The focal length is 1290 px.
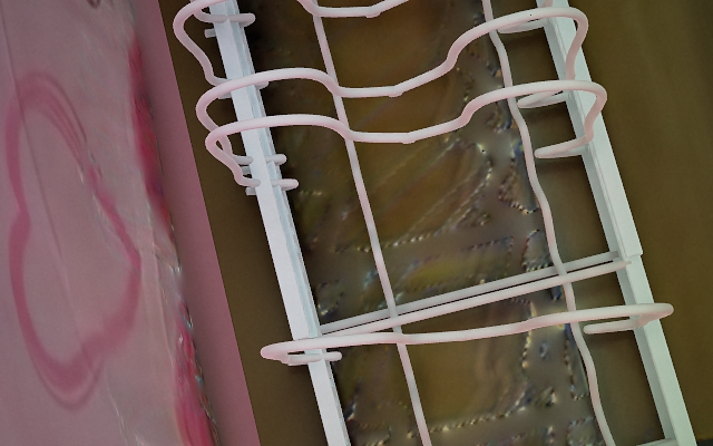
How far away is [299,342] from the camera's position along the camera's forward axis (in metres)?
0.499

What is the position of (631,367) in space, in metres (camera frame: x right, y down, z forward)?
(0.140, 0.074, 0.661)

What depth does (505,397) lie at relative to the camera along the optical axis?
0.663 meters

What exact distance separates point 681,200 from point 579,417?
0.124 m

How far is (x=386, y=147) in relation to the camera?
686 millimetres

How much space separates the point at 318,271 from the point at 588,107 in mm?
163

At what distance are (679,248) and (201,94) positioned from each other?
265mm

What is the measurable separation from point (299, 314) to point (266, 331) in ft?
0.146

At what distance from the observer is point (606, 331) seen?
647mm

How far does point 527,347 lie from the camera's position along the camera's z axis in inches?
26.23

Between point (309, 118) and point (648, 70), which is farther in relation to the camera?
point (648, 70)

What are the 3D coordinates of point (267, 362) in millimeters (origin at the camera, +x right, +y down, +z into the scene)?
(-46, 73, 674)

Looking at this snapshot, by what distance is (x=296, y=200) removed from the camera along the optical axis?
0.686 m

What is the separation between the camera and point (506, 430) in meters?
0.661

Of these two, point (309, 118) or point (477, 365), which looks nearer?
point (309, 118)

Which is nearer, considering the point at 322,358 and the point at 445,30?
the point at 322,358

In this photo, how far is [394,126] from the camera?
688 millimetres
